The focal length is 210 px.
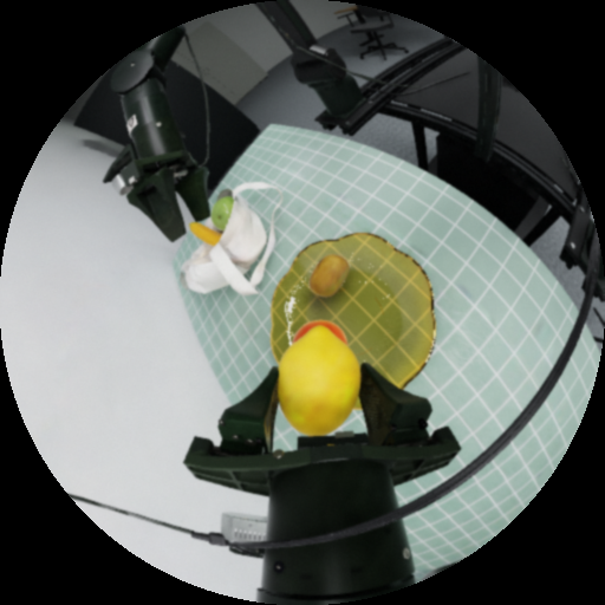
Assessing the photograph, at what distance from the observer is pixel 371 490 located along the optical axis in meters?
0.05

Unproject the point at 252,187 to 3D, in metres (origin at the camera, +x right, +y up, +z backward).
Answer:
(-0.095, 0.218, -0.346)

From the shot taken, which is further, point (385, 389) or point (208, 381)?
point (208, 381)

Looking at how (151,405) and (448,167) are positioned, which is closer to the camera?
(151,405)

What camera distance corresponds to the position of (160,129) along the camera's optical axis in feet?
0.42

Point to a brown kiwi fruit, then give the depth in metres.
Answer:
(323, 281), 0.281 metres

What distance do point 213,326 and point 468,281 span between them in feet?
1.71

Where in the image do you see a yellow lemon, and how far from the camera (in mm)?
(327,362), 127 mm

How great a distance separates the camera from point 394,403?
0.09m

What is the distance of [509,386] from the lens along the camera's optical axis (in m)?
0.17

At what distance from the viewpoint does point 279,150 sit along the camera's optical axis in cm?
45.1

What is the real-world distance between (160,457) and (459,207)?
2.023 ft

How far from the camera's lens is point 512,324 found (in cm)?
18.0

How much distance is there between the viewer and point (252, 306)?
414mm

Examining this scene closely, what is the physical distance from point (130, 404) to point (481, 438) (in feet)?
1.85

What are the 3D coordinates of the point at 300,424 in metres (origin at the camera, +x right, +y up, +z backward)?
(-0.001, -0.085, -0.128)

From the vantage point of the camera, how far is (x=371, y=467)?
61 millimetres

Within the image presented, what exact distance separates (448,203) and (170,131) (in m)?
0.38

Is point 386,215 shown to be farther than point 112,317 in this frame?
No
